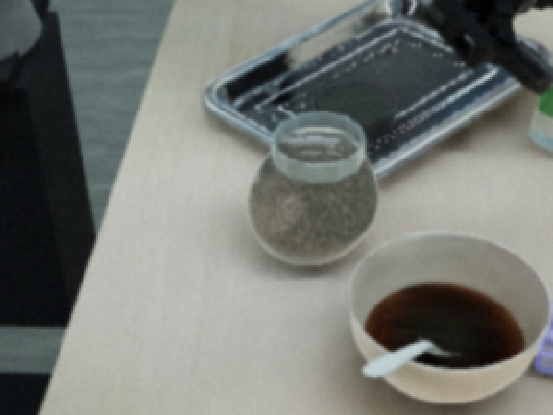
Can you estimate how far the glass jar at <336, 195> is from point <515, 273>? -> 4.8 inches
Compared with point <66, 269>, is the coffee bowl at <454, 294> closer to the camera? Reply YES or NO. -> YES
Can you tell how far the glass jar at <336, 195> is from the camera? -> 27.0 inches
Report the point-to-point distance between the coffee bowl at <454, 294> and point <394, 158>. -> 6.1 inches
Which is closest to the camera between point <79, 108> and point <48, 139>? -> point <48, 139>
Need depth of point <394, 158> from the camera. -> 31.4 inches
